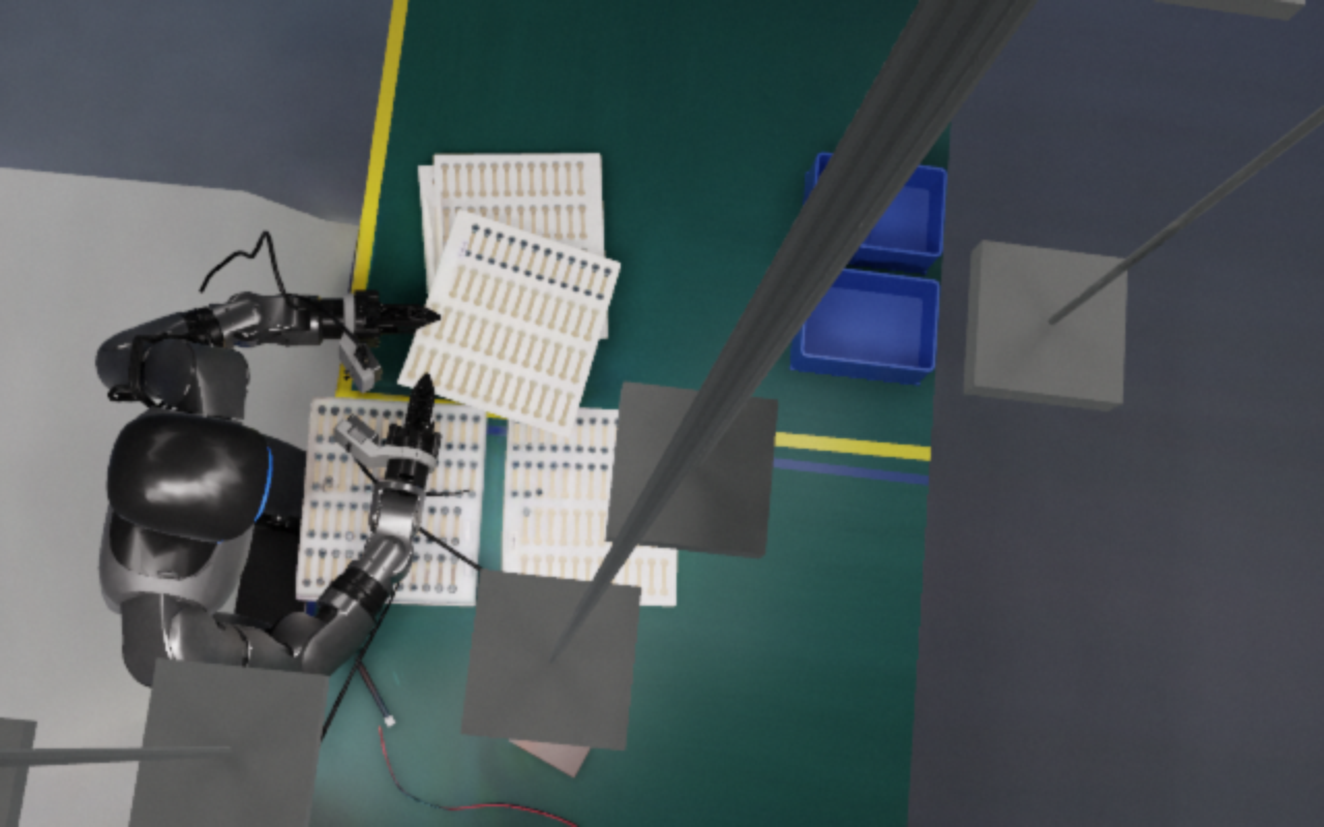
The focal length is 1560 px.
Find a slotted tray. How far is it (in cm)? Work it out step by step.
Position in the image: (518, 294)
Edge pixels: (428, 296), (595, 349)
Size in the image = sqrt((595 - 428)^2 + (349 - 296)^2) = 175 px
True size: about 21.2 cm
Distance = focal length * true size / size in the image = 1560 * 21.2 / 175 = 189.0 cm
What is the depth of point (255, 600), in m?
2.59
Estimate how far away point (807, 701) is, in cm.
190.8
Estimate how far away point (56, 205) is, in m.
2.70
